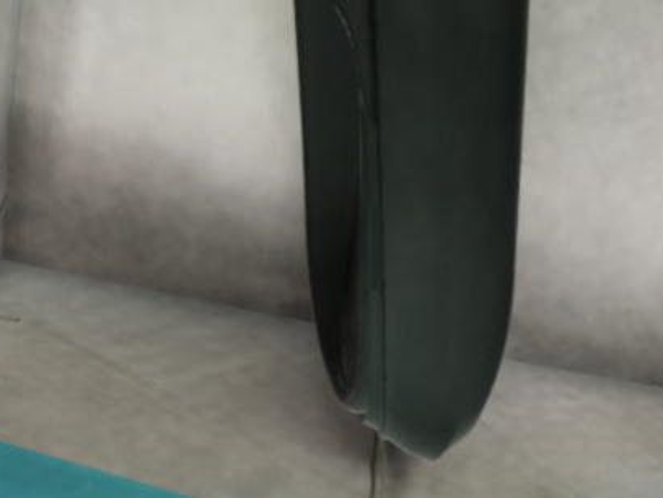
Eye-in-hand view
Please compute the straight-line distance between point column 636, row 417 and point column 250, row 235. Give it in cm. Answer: About 9.4 cm.
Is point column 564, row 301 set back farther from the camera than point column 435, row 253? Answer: Yes.
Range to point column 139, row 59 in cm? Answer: About 28.2 cm.
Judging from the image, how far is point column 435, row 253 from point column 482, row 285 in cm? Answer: About 0.9 cm.
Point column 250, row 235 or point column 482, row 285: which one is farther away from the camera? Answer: Point column 250, row 235.
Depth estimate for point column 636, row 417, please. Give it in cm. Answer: About 28.9 cm.
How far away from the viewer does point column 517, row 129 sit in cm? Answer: About 18.7 cm.
